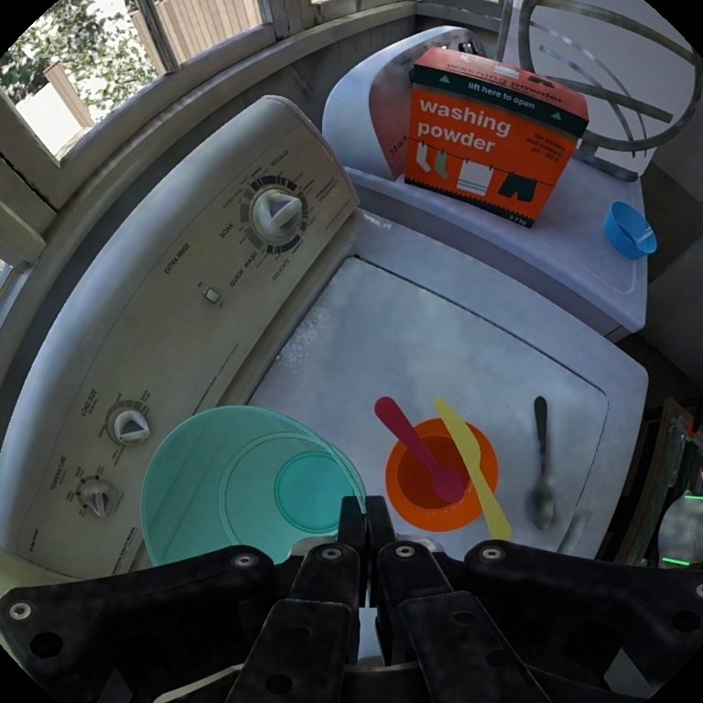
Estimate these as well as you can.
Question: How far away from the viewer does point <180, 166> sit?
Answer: 27.0 cm

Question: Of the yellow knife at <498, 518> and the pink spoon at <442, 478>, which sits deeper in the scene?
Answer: the pink spoon

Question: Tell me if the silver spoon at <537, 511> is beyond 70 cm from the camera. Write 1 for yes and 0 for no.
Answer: 0

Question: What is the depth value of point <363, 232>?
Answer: 43.5 cm

